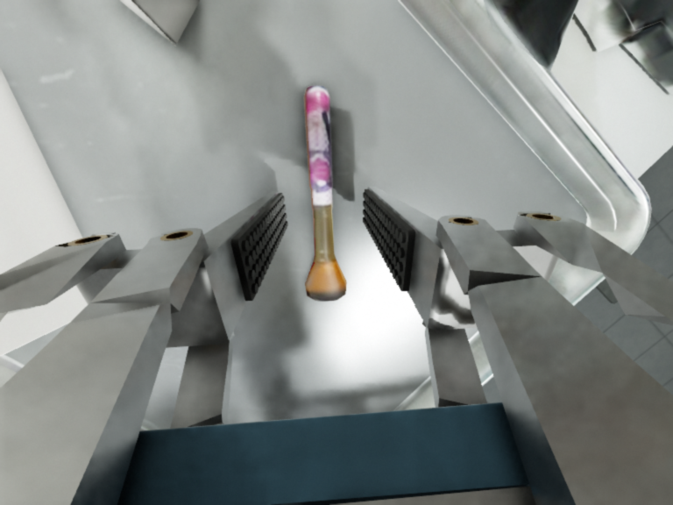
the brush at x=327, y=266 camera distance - 16 centimetres
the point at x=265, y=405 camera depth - 20 centimetres
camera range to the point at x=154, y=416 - 20 centimetres
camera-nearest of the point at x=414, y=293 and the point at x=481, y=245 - The point at x=481, y=245
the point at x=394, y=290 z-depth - 18 centimetres
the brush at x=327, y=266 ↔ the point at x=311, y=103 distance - 11 centimetres
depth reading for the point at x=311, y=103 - 14 centimetres
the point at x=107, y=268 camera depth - 5 centimetres
